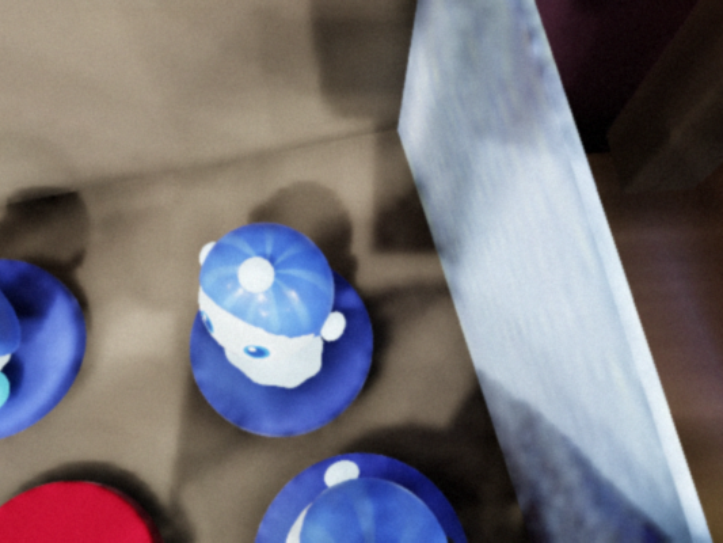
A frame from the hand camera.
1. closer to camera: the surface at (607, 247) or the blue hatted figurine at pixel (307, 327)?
the surface at (607, 247)
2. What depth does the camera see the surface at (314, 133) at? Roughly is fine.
17 cm
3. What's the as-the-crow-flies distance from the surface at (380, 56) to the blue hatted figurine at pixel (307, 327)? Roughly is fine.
7 cm
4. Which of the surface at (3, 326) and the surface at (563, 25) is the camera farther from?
the surface at (563, 25)
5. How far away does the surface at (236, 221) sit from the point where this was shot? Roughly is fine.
17 cm
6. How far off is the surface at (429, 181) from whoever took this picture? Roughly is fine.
16 cm
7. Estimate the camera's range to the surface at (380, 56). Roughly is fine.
15 cm
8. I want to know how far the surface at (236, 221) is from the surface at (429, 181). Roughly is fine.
5 cm
